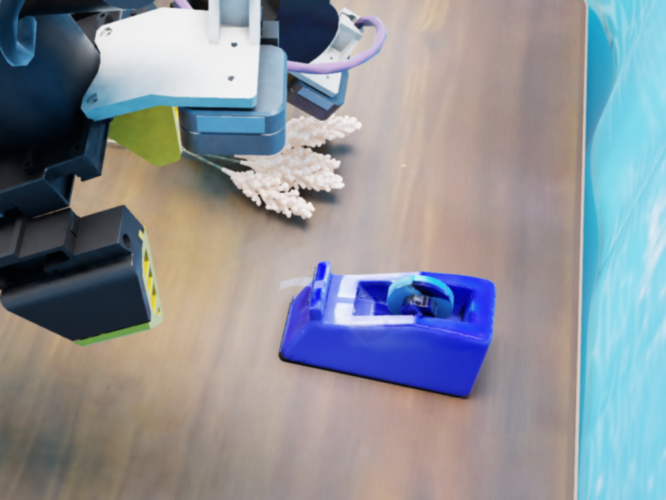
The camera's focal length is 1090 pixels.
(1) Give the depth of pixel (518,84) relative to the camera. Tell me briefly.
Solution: It's roughly 1.014 meters from the lens.
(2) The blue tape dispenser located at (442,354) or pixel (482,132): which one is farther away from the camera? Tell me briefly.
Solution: pixel (482,132)
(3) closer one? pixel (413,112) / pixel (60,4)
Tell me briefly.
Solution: Pixel (60,4), I think.
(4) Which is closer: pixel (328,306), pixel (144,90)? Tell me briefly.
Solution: Pretty sure it's pixel (144,90).
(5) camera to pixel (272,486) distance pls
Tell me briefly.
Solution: Estimated at 0.725 meters.
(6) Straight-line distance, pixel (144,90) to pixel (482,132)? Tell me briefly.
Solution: 0.594 meters or so.
